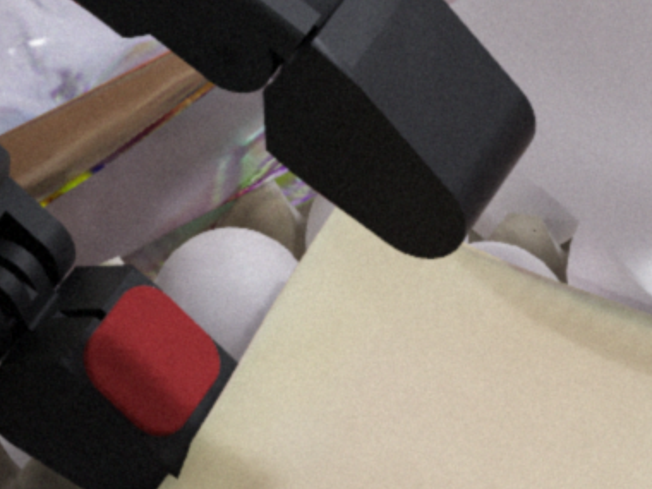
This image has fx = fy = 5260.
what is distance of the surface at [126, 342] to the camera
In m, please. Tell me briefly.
That's 1.22 m.
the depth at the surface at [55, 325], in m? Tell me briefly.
It's roughly 1.23 m from the lens.
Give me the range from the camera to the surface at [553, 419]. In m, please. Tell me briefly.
The camera is 1.25 m from the surface at [553, 419].
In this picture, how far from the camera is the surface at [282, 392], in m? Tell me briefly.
It's roughly 1.24 m from the lens.
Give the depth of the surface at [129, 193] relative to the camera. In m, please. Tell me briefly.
1.36 m.
